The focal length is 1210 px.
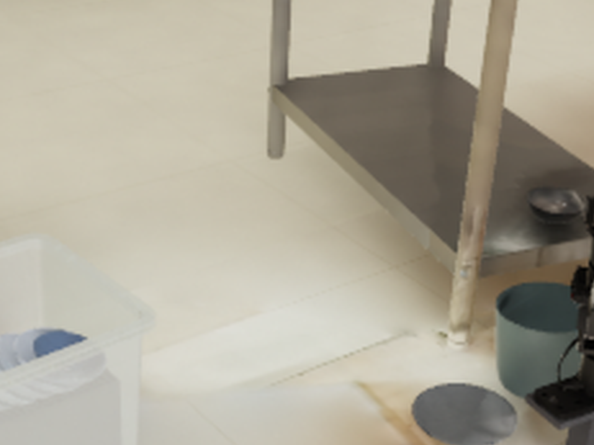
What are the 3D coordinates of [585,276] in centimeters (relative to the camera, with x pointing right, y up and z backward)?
(47.6, -8.9, -197.3)

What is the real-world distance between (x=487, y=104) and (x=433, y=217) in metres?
0.345

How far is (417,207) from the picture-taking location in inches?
90.95

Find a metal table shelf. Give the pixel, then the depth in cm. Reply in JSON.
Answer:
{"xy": [392, 137], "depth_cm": 259.8}

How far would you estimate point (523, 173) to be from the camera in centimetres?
246.9

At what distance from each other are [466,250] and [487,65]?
342 millimetres

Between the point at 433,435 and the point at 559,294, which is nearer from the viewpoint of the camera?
the point at 433,435

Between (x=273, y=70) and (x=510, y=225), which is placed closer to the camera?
(x=510, y=225)

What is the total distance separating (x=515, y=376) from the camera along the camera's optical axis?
6.621 ft

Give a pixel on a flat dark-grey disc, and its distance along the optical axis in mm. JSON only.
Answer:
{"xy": [469, 415], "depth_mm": 2042}

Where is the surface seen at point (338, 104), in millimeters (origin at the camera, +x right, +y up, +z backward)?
(94, 268, -2750)

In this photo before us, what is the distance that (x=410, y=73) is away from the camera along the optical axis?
2949 millimetres

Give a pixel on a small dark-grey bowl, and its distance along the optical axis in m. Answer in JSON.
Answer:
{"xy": [541, 201], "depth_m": 2.327}

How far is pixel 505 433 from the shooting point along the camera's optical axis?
78.35 inches

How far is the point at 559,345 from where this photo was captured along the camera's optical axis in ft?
6.427

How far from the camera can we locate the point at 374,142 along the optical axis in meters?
2.569

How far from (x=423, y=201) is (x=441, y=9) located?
0.767 m

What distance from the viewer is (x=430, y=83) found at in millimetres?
2895

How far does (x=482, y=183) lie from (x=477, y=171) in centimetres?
2.5

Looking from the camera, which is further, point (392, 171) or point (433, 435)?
point (392, 171)
